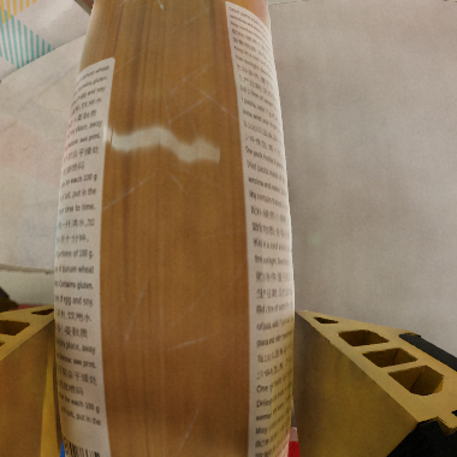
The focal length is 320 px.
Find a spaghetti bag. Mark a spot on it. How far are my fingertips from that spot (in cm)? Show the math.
Where the fingertips would meet: pixel (183, 323), depth ≈ 9.5 cm
Spaghetti bag: pixel (158, 399), depth ≈ 6.5 cm
Ahead = object depth - fingertip depth = 6.5 - 9.5 = -3.0 cm
Right of the fingertips ≈ -0.5 cm
Down from the fingertips ≈ 0.9 cm
Total distance = √(ahead² + right² + down²) = √((-3.0)² + (-0.5)² + 0.9²) = 3.2 cm
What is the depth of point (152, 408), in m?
0.064
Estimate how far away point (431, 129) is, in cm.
11.1
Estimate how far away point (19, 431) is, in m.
0.052
